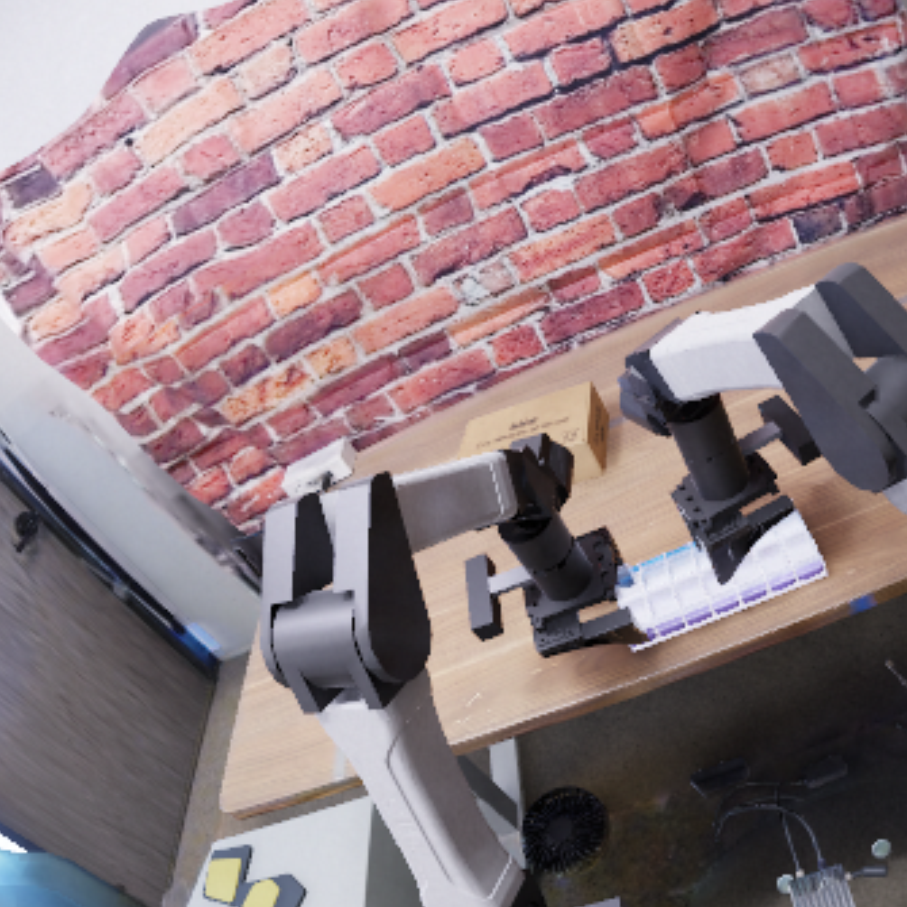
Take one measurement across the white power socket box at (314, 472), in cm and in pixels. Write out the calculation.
Real span ≈ 15.7 cm
Edges: (281, 489), (355, 452)
Apparent span = √((355 − 281)² + (489 − 452)²) = 83 px
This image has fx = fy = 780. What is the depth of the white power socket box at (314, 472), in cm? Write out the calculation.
Distance from the camera = focal length × real span ÷ apparent span = 780 × 15.7 ÷ 83 = 147.5 cm
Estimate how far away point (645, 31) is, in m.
0.982
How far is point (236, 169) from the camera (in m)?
1.066
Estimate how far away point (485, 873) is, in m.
0.516
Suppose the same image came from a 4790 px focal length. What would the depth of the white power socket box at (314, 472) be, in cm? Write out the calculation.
Distance from the camera = focal length × real span ÷ apparent span = 4790 × 15.7 ÷ 83 = 906.1 cm
